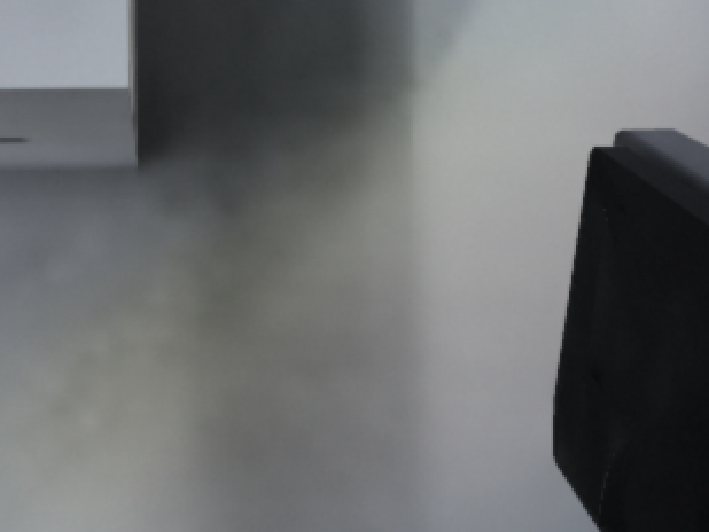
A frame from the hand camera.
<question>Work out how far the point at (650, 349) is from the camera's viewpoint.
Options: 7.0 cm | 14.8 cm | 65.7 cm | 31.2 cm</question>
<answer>7.0 cm</answer>
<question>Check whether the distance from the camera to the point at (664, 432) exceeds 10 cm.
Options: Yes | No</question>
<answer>No</answer>
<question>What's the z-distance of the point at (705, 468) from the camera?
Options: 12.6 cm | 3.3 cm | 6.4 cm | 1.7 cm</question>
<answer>6.4 cm</answer>
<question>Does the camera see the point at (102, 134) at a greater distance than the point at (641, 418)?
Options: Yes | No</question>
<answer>Yes</answer>
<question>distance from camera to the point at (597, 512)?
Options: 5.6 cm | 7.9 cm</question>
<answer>7.9 cm</answer>
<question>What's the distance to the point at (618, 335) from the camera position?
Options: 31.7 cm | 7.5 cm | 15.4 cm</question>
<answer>7.5 cm</answer>
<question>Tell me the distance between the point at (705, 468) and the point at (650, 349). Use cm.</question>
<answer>0.9 cm</answer>
